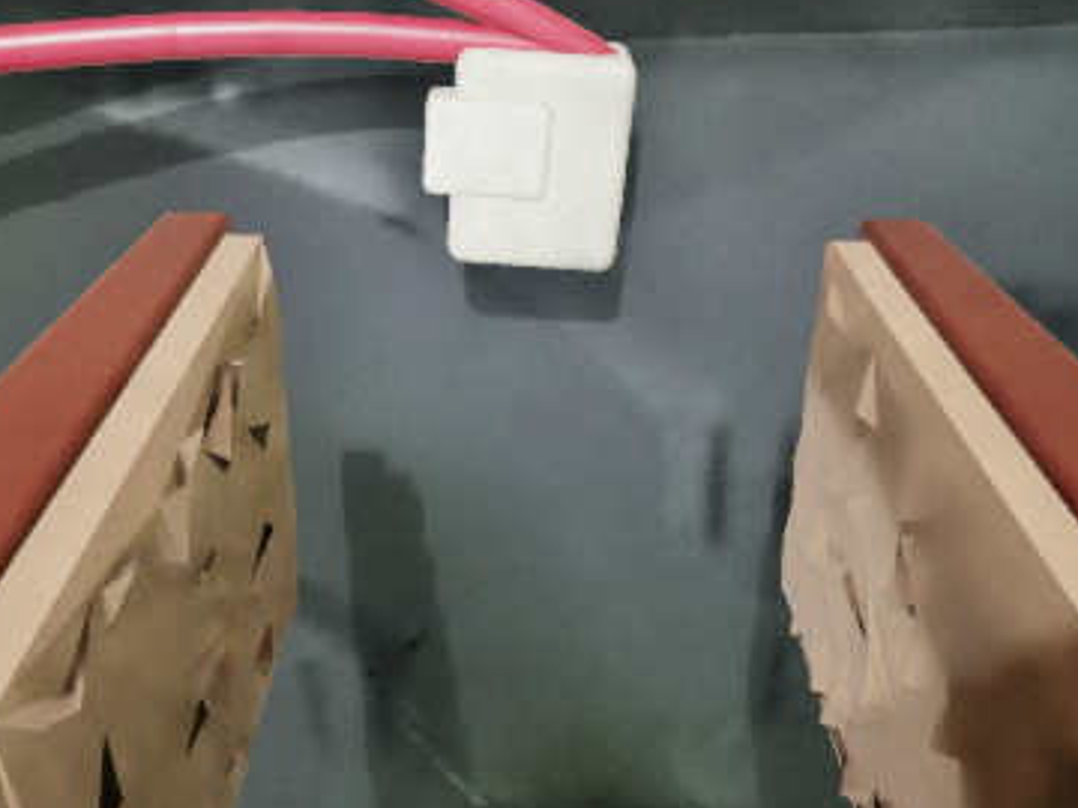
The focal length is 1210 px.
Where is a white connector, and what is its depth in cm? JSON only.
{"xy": [537, 187], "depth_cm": 8.6}
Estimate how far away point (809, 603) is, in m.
0.066
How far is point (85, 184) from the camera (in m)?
0.095
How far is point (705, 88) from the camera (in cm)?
9.2
